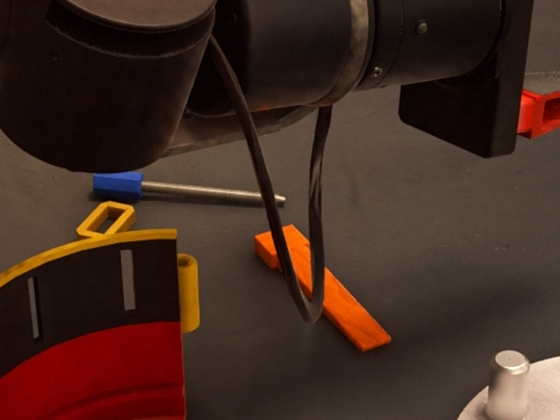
Q1. What's the as-the-crow-flies distance from the rod at [127, 183] to the link at [124, 211]? In inches, please.
A1. Around 0.7 inches, point to point.

Q2. What's the as-the-crow-flies distance from the point at [375, 161] to the wedge at [355, 315]? In inches, please.
A2. Around 5.2 inches, point to point.

Q3. What's the as-the-crow-flies distance from the point at [484, 80] to the point at [405, 408]? In inches, please.
A3. Around 5.4 inches, point to point.

Q4. What's the as-the-crow-flies distance from the point at [170, 235] to the point at [535, 97]? In inches, please.
A4. Around 5.7 inches, point to point.

Q5. What's the as-the-crow-flies distance from the point at [75, 104] to the point at [174, 129]? In inches, please.
A5. Around 1.7 inches, point to point.

Q6. How far does the camera sit from the link at [124, 211]? In inches, please.
A6. That's 31.7 inches.

Q7. Taking the point at [535, 97] as the reference, how far behind it is the point at [375, 161] in depth? In inches, please.
A7. 7.4 inches farther.

Q8. How far does the camera sit from the wedge at [355, 315]? In inches, please.
A8. It's about 29.0 inches away.

